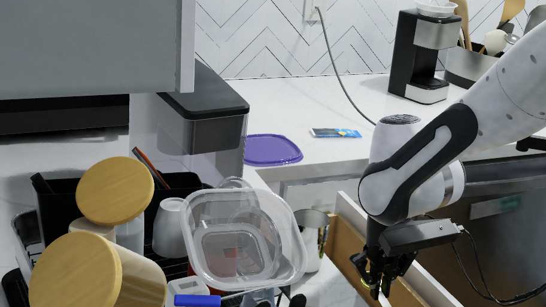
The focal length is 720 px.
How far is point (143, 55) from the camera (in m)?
0.917
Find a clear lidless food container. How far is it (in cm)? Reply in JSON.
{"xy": [220, 255], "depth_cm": 96.6}
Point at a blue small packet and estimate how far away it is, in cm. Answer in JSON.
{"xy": [346, 133], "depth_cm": 187.0}
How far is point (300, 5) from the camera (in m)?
2.205
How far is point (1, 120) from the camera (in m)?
1.598
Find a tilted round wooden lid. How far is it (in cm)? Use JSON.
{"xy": [108, 192], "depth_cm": 100.5}
